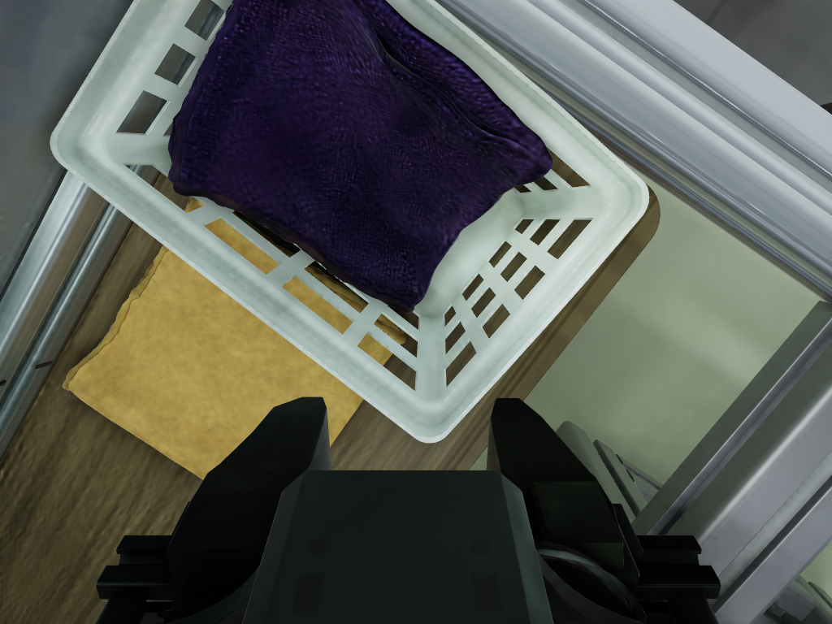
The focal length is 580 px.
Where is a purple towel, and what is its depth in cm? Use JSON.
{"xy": [367, 176], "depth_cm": 20.5}
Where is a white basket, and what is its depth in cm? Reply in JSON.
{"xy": [100, 168], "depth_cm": 17.7}
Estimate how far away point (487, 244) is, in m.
0.225
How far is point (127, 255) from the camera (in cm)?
23.5
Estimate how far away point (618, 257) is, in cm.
22.6
